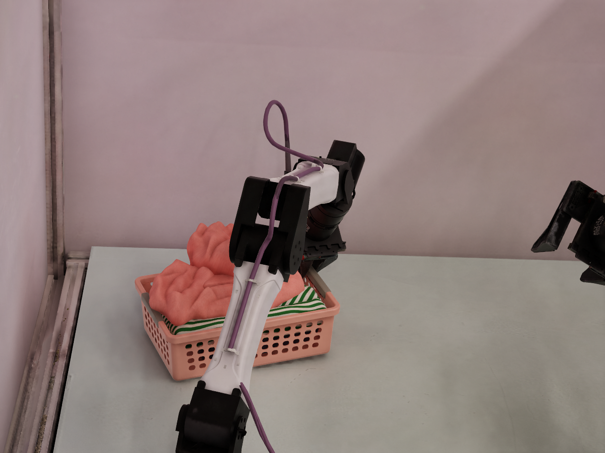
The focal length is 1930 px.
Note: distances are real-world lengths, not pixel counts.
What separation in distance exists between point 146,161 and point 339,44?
0.39 m

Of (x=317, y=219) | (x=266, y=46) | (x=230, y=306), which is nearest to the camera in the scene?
(x=230, y=306)

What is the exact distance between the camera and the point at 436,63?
10.592 ft

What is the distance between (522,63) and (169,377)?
0.80 meters

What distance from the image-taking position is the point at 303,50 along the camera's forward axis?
3.21 m

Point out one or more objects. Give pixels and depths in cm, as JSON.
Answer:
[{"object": "pink laundry basket", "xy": [302, 319], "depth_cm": 298.8}]

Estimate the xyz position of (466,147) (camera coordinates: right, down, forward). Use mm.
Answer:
(281, -135, 3300)

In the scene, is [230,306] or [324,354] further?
[324,354]

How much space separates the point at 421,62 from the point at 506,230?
0.35 m

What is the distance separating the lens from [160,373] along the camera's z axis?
3.00m

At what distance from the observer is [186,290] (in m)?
2.96

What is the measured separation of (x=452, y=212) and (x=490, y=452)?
630 millimetres

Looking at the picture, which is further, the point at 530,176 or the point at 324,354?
the point at 530,176

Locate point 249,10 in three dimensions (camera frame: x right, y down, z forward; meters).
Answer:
(-0.087, -0.357, 3.182)

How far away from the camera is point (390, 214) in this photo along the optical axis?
11.013 ft

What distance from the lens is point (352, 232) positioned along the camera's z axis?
337.2 centimetres

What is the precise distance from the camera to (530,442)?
2.87 m

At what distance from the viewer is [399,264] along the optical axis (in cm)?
335.5
